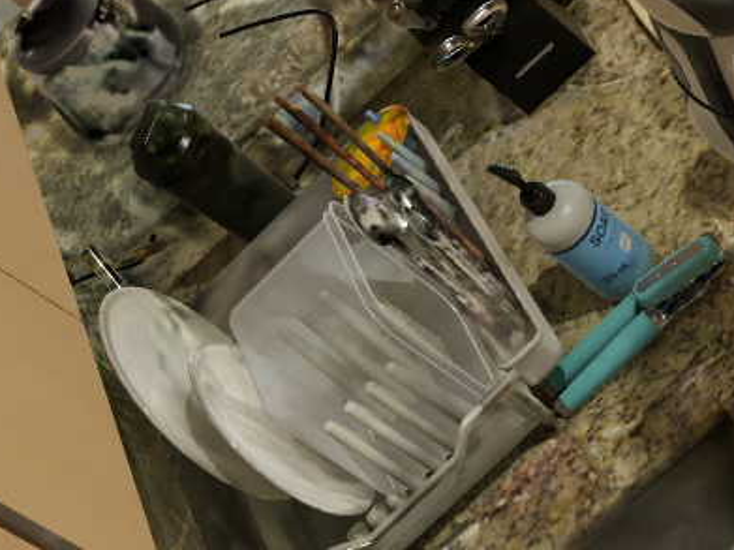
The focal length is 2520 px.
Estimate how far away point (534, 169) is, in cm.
249.7
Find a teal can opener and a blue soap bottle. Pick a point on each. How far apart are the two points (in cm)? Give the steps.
Teal can opener: pixel (688, 263), depth ≈ 222.6 cm
Blue soap bottle: pixel (601, 241), depth ≈ 226.5 cm
Difference in the image plane ≈ 7.7 cm
Depth difference = 226.5 - 222.6 = 3.9 cm
Straight-line distance = sqrt(difference in the image plane^2 + depth difference^2) = sqrt(7.7^2 + 3.9^2) = 8.6 cm
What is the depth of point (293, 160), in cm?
274.3
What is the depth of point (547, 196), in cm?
224.3
